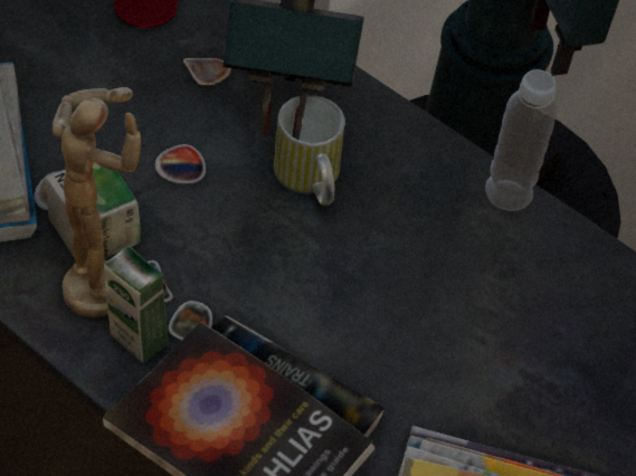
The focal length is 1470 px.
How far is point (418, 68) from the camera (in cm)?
296.3
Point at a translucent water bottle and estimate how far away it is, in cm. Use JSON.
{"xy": [513, 184], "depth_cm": 173.7}
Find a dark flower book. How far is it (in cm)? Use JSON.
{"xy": [197, 401], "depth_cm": 151.9}
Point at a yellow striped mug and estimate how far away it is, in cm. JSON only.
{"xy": [315, 160], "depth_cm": 171.0}
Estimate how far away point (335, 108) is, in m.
1.74
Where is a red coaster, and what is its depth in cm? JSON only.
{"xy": [160, 6], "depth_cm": 194.6}
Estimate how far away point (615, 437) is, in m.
1.59
